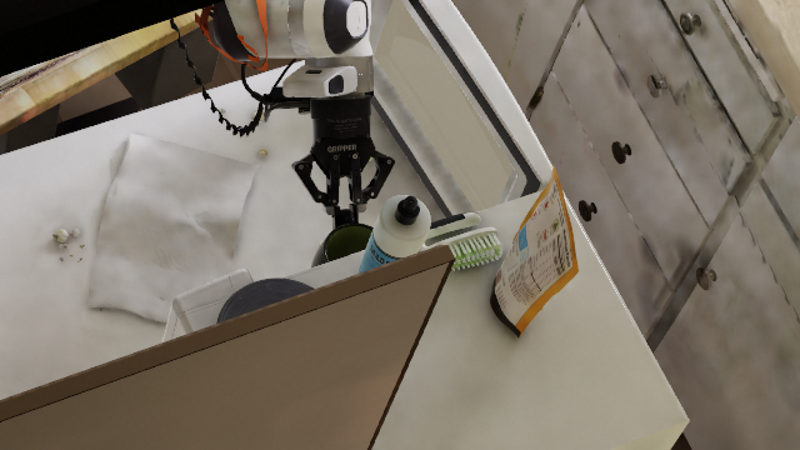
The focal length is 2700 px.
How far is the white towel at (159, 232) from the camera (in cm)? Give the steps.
Physical size ≈ 18.0 cm
Opposite edges: (102, 217), (233, 252)
Size in the image = √((233 - 102)² + (252 - 217)²) = 136 px
Depth = focal length · physical size / size in the image = 2700 · 18.0 / 136 = 357.4 cm
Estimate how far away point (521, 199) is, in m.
3.373
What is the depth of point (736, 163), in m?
3.968
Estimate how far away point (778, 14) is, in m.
3.718
